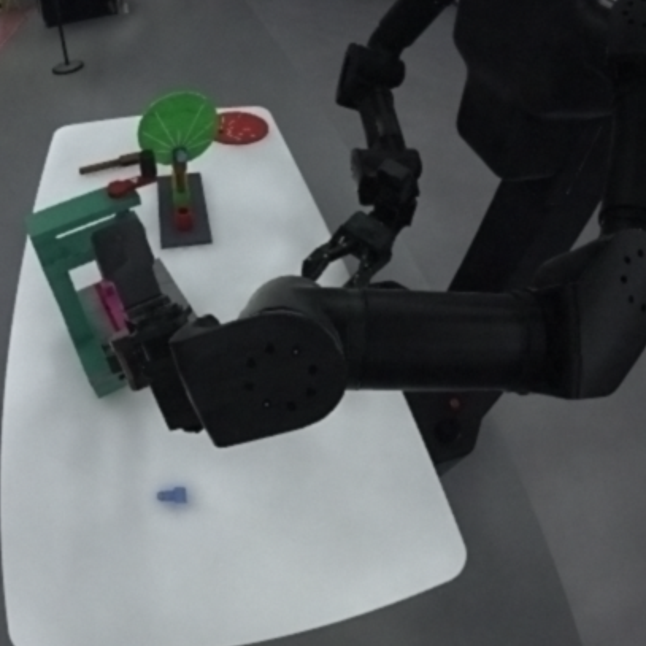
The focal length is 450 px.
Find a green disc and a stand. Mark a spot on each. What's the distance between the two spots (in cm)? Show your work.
Green disc: pixel (157, 132), depth ≈ 73.1 cm
Stand: pixel (188, 219), depth ≈ 80.9 cm
Gap in the image plane ≈ 15.1 cm
Depth gap = 80.9 - 73.1 = 7.8 cm
Total distance = sqrt(gap in the image plane^2 + depth gap^2) = sqrt(15.1^2 + 7.8^2) = 17.0 cm
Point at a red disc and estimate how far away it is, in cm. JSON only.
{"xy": [256, 129], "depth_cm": 111.3}
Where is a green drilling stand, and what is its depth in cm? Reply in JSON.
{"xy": [70, 215], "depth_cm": 45.4}
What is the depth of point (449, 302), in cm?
29.6
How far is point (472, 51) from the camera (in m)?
0.585
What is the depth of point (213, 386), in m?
0.257
